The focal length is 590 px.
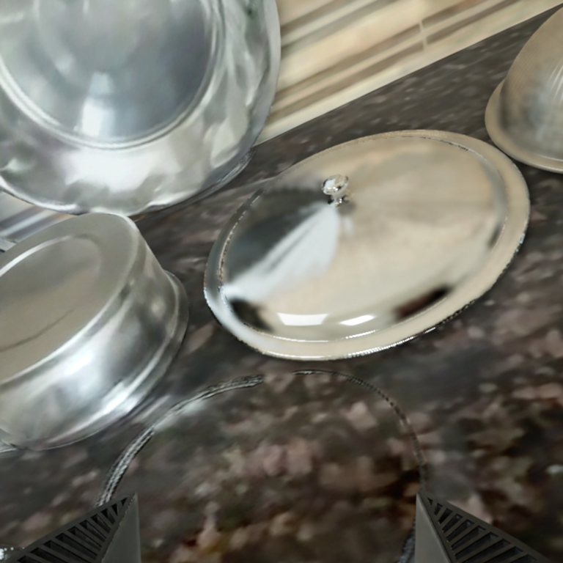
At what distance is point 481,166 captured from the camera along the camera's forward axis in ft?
1.23

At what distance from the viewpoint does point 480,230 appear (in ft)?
1.10

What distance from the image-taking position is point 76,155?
1.658ft

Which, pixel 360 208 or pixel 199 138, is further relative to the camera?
pixel 199 138

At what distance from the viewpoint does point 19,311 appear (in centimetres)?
36.4

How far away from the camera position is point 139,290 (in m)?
0.35

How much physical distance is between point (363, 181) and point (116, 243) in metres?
0.17

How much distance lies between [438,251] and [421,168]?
0.08m

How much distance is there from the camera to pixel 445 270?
32.3 centimetres

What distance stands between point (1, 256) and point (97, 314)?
0.15 m

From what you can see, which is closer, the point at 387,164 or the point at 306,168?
the point at 387,164

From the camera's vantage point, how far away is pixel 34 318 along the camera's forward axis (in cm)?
35.2

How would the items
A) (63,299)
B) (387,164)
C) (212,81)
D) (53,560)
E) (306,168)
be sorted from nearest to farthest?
(53,560) < (63,299) < (387,164) < (306,168) < (212,81)

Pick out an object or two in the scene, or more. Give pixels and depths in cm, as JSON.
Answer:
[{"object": "round silver metal container", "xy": [72, 334], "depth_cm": 32.5}, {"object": "silver steel lid", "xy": [312, 257], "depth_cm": 35.9}]

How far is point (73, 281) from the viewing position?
0.36 m

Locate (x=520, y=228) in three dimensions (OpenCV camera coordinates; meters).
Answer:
(0.136, -0.030, 0.335)

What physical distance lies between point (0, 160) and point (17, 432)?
231 mm

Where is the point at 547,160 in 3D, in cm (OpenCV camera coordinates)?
(16.5, -7.5, 36.5)
